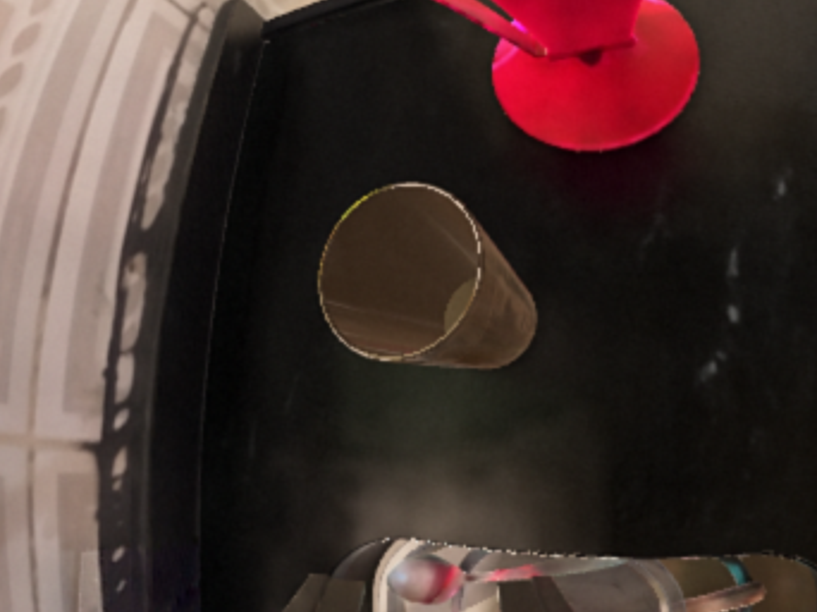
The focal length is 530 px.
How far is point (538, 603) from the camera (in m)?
0.089
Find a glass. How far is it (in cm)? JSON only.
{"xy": [431, 261], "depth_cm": 25.4}
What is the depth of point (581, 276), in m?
0.271
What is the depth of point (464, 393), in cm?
27.7
